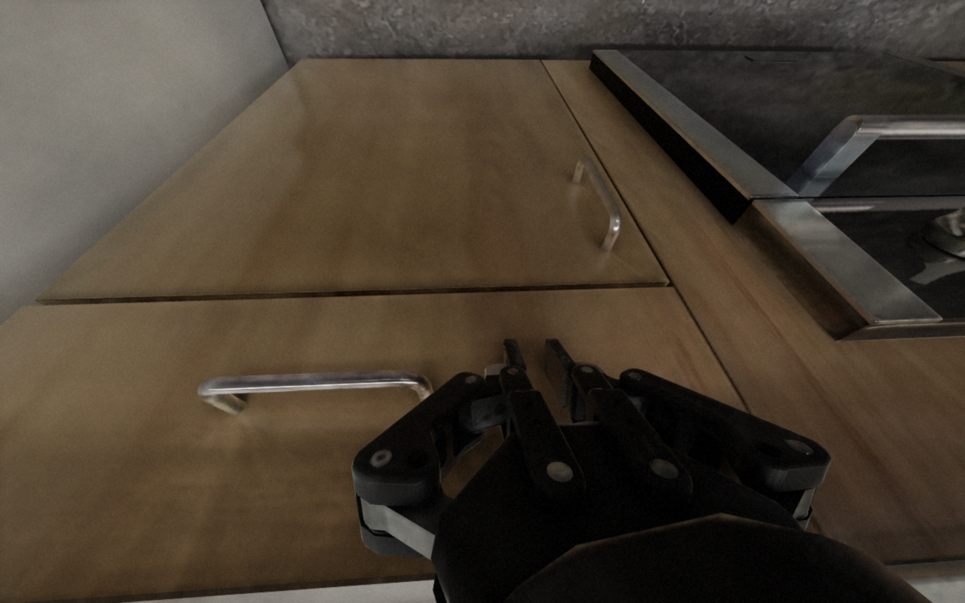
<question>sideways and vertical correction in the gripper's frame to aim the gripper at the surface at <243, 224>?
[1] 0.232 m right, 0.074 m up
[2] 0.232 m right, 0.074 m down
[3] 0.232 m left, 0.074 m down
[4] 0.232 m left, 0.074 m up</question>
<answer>[4] 0.232 m left, 0.074 m up</answer>
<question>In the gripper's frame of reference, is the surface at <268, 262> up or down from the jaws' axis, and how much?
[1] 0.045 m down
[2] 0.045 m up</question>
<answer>[2] 0.045 m up</answer>
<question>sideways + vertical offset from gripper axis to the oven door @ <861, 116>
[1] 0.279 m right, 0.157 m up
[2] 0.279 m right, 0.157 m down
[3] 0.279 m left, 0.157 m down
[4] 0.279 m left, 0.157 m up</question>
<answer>[1] 0.279 m right, 0.157 m up</answer>
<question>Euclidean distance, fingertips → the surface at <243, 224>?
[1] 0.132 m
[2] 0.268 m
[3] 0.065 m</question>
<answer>[2] 0.268 m</answer>
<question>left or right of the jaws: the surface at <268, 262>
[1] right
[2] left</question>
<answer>[2] left</answer>
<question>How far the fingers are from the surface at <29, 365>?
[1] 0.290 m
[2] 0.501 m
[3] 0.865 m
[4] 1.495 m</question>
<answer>[1] 0.290 m</answer>
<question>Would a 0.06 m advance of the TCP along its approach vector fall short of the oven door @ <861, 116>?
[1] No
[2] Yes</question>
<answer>[2] Yes</answer>
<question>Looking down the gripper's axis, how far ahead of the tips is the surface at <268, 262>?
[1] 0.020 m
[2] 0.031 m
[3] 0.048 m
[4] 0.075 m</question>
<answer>[4] 0.075 m</answer>
